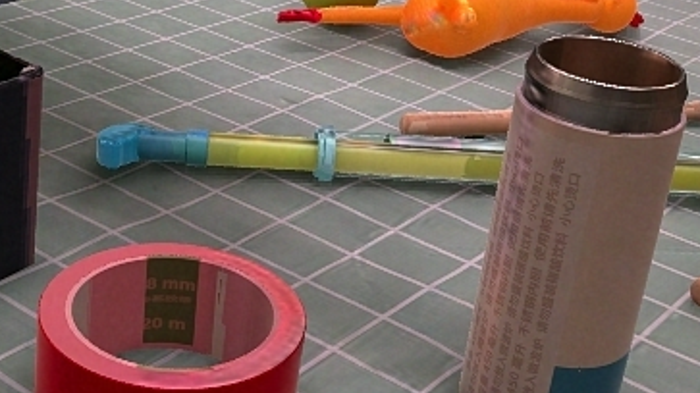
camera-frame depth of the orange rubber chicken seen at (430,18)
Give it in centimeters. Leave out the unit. 88.2
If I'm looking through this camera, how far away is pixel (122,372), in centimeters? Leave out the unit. 43.7
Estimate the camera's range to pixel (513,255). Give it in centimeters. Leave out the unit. 47.4
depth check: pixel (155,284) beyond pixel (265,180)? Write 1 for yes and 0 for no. 0
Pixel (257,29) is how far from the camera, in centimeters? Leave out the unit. 92.5
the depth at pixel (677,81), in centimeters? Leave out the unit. 44.7
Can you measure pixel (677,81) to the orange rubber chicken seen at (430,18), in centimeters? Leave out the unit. 44.8
